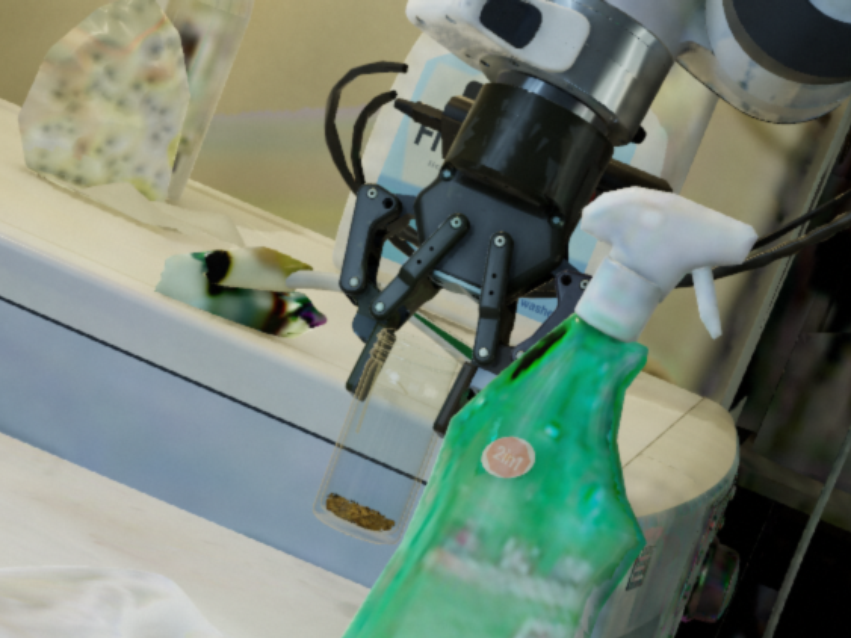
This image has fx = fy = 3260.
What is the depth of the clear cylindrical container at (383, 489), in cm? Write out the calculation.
True size ≈ 10.9 cm
Edges: (351, 536), (425, 338)
Size in the image = sqrt((425 - 351)^2 + (536 - 338)^2) = 211 px
Depth = focal length * true size / size in the image = 3260 * 10.9 / 211 = 168.4 cm
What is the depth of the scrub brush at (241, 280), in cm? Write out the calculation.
True size ≈ 8.9 cm
Edges: (174, 255), (317, 309)
Size in the image = sqrt((317 - 174)^2 + (309 - 255)^2) = 153 px
Depth = focal length * true size / size in the image = 3260 * 8.9 / 153 = 189.6 cm
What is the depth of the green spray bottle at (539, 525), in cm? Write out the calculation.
True size ≈ 10.3 cm
Edges: (430, 471), (626, 569)
Size in the image = sqrt((626 - 430)^2 + (569 - 471)^2) = 219 px
Depth = focal length * true size / size in the image = 3260 * 10.3 / 219 = 153.3 cm
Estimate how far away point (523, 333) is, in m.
2.264
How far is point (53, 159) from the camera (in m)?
2.173
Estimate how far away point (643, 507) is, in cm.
181.4
